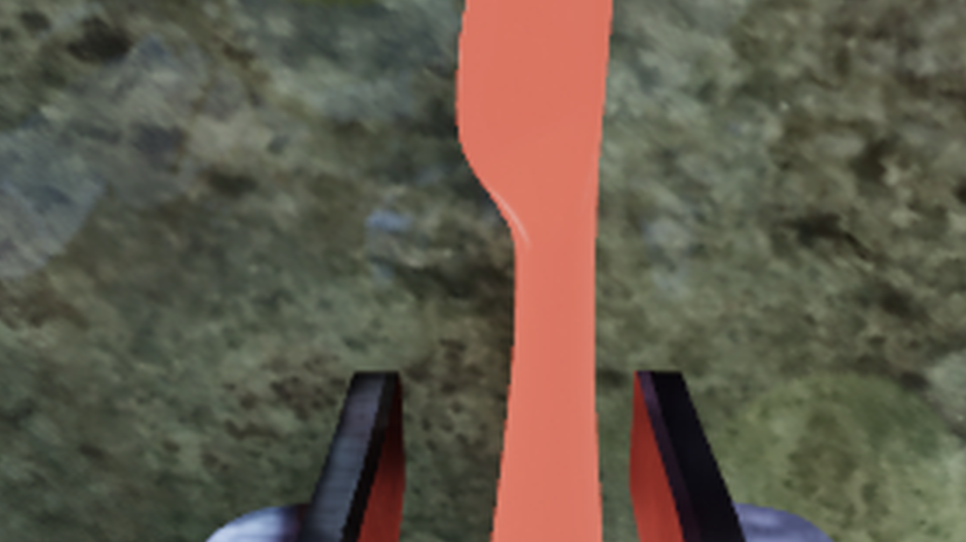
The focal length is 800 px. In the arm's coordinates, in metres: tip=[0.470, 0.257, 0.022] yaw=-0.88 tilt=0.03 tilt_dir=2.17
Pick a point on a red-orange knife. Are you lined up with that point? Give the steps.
Red-orange knife: pixel (544, 110)
Going straight down, the gripper lands at: (518, 399)
Offset right in the image ≈ 0.004 m
Offset up in the image ≈ 0.047 m
Image right, in the arm's axes = (cos(yaw), sin(yaw)) = (cos(-0.88), sin(-0.88)) = (0.637, -0.771)
Image up, in the arm's axes = (-sin(yaw), cos(yaw)) = (0.771, 0.637)
Move = offset right × image right + offset up × image up = 0.004 × (0.637, -0.771) + 0.047 × (0.771, 0.637) = (0.039, 0.027) m
Target = tip + move = (0.470, 0.257) + (0.039, 0.027) = (0.509, 0.284) m
Distance to move = √(0.039² + 0.027²) = 0.047 m
Lined up (within 0.02 m)? 0.047 ≥ 0.02, so no
